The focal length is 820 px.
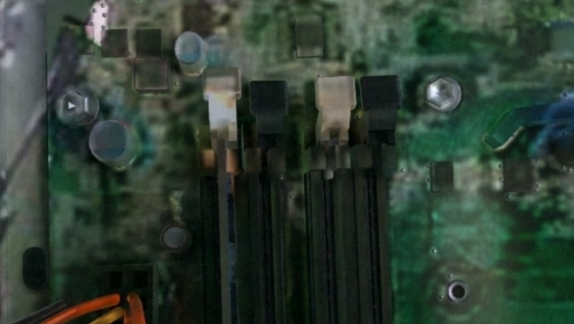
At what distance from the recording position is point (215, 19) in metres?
0.167

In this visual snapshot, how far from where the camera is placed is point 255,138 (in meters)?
0.159

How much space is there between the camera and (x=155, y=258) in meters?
0.161

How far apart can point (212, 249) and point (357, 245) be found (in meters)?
0.028

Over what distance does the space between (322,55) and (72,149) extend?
0.053 metres

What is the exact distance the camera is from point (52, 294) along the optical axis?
0.521 ft

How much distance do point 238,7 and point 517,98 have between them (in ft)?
0.194

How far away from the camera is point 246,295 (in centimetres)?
15.5

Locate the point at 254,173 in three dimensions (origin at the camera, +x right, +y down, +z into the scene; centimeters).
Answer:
(-0.6, 0.2, 15.5)

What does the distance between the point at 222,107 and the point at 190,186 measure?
0.021 meters

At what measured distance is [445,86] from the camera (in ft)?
0.539

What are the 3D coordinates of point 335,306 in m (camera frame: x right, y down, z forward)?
(0.009, 0.027, 0.155)

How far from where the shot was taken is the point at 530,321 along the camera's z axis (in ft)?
0.534

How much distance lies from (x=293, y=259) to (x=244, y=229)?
0.013 m

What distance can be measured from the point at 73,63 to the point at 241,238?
0.049 metres

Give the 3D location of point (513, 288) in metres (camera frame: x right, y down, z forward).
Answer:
(0.045, 0.025, 0.163)

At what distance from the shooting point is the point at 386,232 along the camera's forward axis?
15.7 centimetres

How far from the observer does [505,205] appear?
16.5cm
